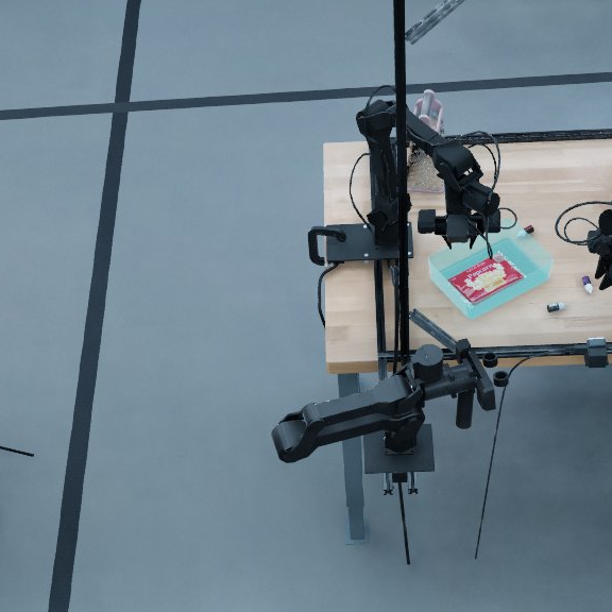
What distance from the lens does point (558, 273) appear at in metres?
3.605

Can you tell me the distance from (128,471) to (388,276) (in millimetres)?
1178

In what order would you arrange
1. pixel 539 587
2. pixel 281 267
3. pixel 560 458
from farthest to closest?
1. pixel 281 267
2. pixel 560 458
3. pixel 539 587

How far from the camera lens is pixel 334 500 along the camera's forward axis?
4271mm

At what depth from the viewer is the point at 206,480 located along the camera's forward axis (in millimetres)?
4345

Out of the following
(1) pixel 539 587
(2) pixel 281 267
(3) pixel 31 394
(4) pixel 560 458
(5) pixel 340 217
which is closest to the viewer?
(5) pixel 340 217

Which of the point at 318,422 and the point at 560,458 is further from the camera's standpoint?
the point at 560,458

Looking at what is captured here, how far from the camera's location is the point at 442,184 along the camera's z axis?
12.503 feet

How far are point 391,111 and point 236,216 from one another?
5.913 ft

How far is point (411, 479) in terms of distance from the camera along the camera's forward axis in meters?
3.208

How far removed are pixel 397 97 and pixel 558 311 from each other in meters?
0.884

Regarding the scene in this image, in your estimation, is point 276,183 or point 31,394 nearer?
point 31,394

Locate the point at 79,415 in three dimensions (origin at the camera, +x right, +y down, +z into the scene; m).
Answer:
(-0.683, 0.331, 4.533)

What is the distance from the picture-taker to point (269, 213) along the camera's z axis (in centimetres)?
507.6

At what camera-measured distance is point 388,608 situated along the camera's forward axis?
4.028 meters

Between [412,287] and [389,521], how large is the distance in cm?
89.1

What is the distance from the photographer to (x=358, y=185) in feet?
12.644

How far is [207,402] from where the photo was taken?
4540 millimetres

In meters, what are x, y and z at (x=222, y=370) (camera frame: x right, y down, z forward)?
(-0.257, 0.198, 4.621)

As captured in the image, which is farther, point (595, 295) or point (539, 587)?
point (539, 587)

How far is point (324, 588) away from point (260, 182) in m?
1.636

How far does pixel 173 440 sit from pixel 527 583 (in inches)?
44.20

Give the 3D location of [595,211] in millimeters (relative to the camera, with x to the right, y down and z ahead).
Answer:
(725, -235, 3738)
